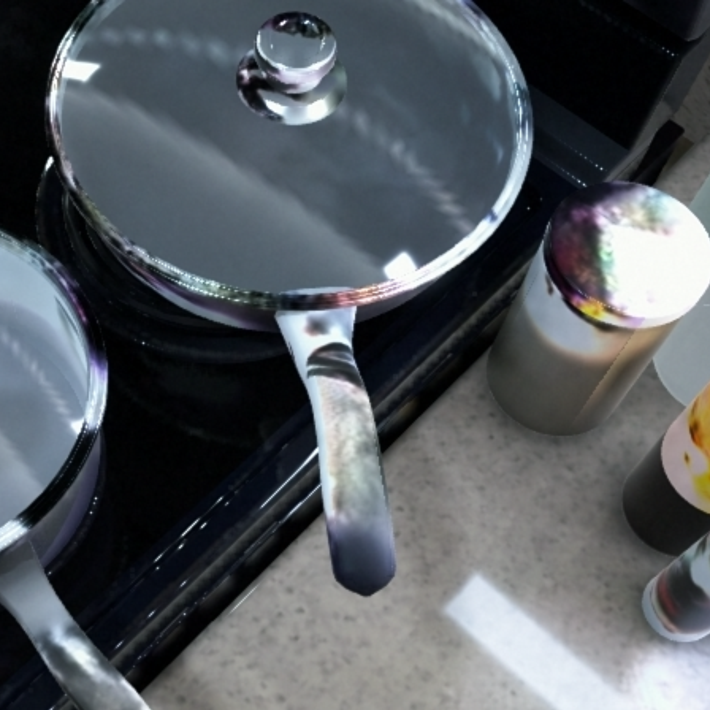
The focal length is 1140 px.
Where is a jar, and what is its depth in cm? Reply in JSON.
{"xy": [629, 263], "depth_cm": 57.0}
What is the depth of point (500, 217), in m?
0.59
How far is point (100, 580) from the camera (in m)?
0.59
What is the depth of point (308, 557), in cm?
65.0
